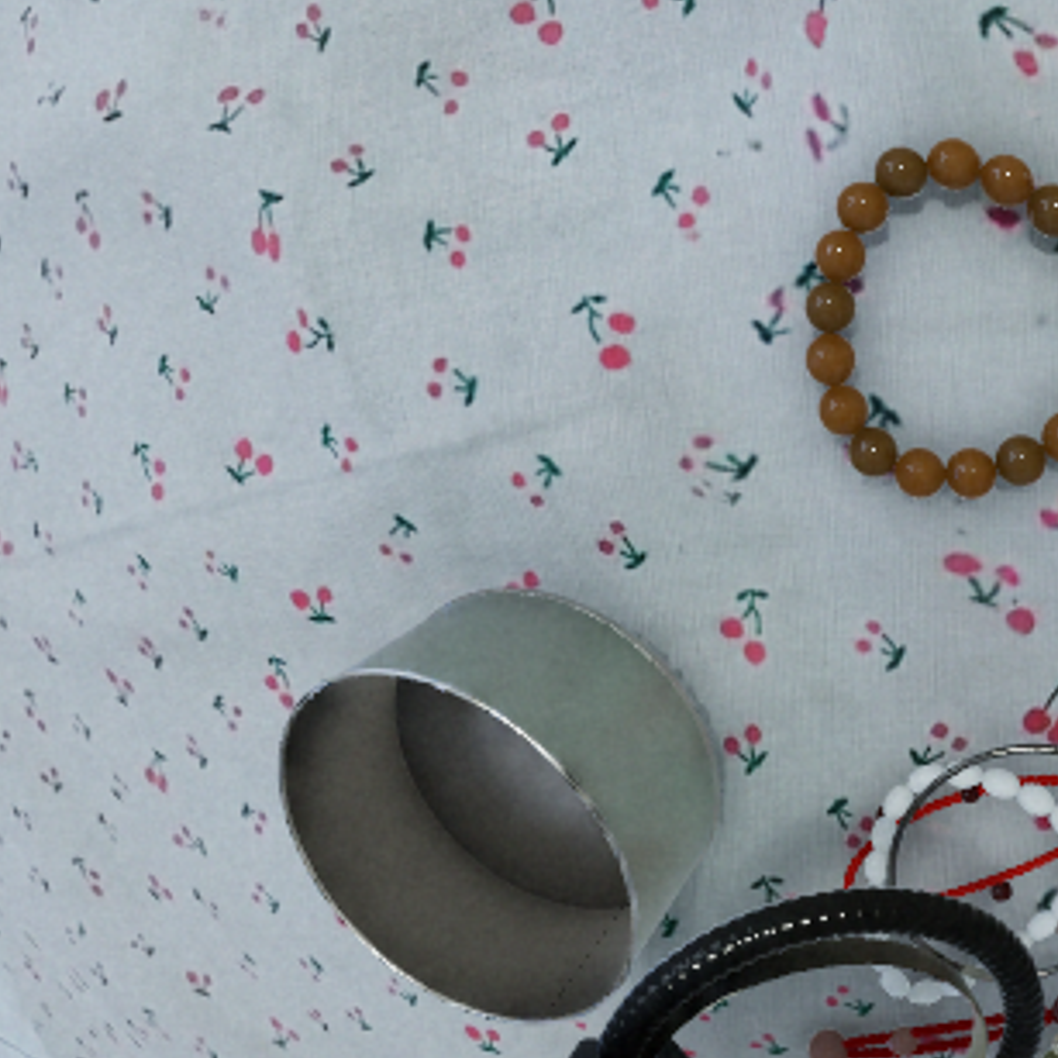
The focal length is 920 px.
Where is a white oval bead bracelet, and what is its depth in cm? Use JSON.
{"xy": [1011, 784], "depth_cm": 19.0}
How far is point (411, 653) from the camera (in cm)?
19.6
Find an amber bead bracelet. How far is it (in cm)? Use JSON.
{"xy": [856, 201], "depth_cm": 16.2}
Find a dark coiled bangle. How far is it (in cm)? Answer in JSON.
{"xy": [970, 939], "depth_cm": 12.5}
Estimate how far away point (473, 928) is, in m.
0.244
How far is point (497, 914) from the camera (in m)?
0.250
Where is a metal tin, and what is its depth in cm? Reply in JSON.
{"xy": [435, 759], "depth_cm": 26.0}
